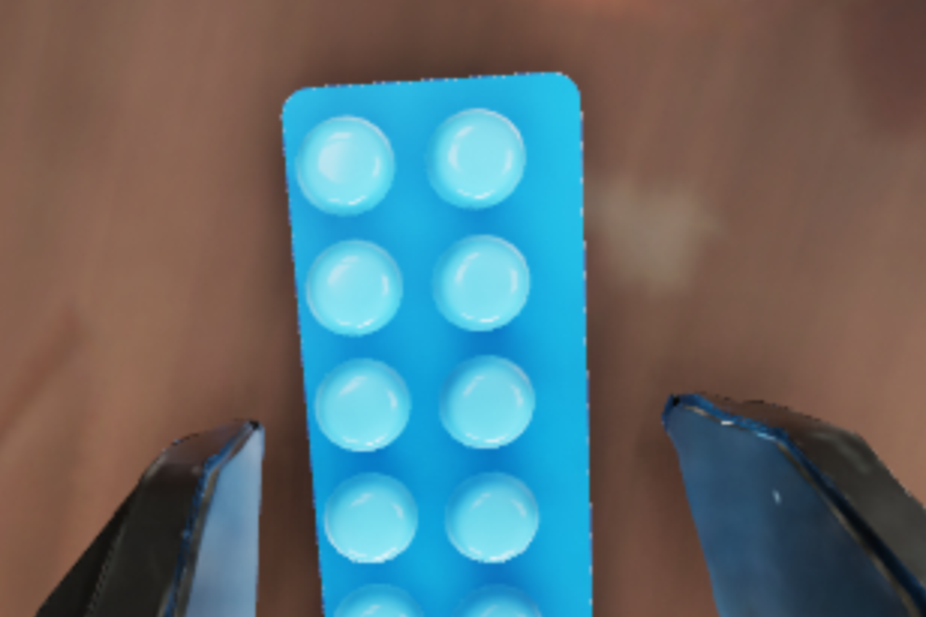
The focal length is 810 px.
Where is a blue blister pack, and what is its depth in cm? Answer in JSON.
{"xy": [470, 452], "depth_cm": 11.8}
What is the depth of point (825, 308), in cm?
11.8
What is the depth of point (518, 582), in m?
0.121
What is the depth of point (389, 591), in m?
0.120
